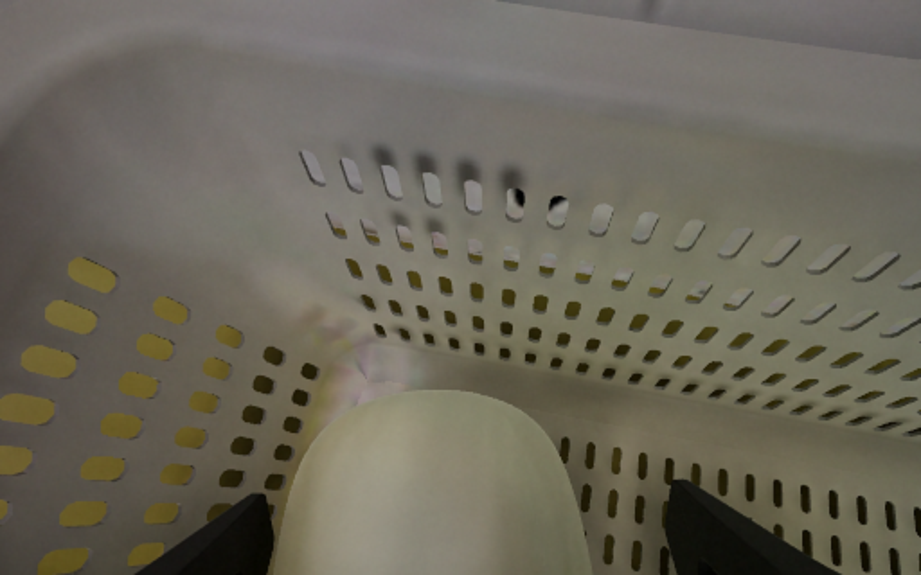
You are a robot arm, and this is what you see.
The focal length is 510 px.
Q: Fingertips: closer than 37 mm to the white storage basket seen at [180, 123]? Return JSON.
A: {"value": false}
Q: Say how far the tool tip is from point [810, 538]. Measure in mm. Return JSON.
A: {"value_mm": 104}
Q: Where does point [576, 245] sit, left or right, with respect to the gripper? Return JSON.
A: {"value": "right"}
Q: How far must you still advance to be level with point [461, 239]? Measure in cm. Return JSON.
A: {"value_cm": 1.4}
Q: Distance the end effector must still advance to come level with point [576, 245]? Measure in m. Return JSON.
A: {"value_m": 0.008}
